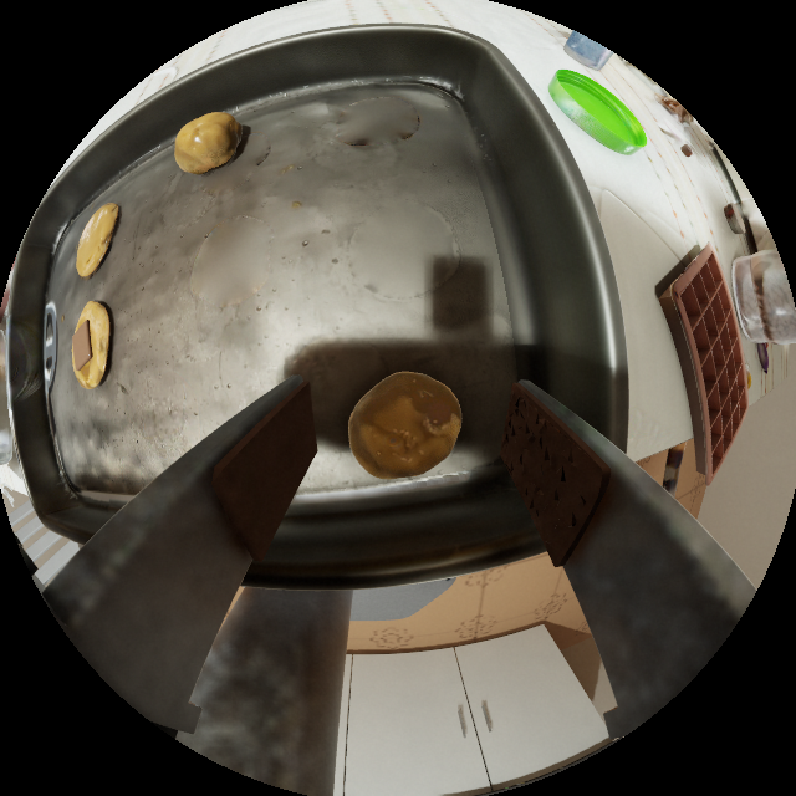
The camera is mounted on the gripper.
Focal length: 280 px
Give me the width of the dough ball at (398, 430), please.
1: 1.8 inches 2: 12.8 inches 3: 6.7 inches 4: 3.5 inches
Answer: 1
Please tell me the depth of the dough ball at (398, 430) as seen from the camera.
1: 7.8 inches 2: 3.8 inches 3: 0.9 inches 4: 1.9 inches
Answer: 2
What's the distance to the ice cube tray at (703, 306) from the camera position?
1: 7.8 inches 2: 4.6 inches 3: 22.1 inches 4: 13.1 inches
Answer: 2
